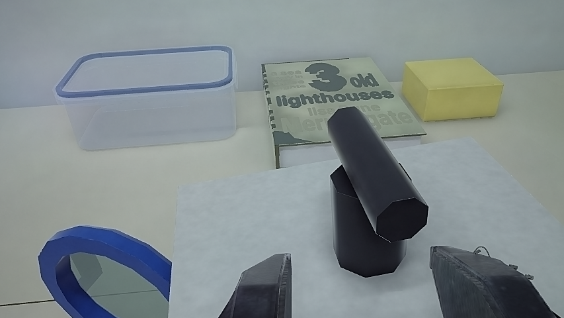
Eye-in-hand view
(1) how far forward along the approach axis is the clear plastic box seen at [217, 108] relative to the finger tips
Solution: 42.7 centimeters
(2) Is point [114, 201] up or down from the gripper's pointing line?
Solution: down
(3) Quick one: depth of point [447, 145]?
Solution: 19.8 centimeters
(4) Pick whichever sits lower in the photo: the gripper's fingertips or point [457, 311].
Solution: point [457, 311]
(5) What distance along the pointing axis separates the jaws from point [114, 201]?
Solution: 31.5 centimeters
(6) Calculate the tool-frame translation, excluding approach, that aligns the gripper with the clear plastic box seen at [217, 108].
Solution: 11.5 centimeters left; 8.1 centimeters down
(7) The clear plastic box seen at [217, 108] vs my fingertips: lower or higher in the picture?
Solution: higher
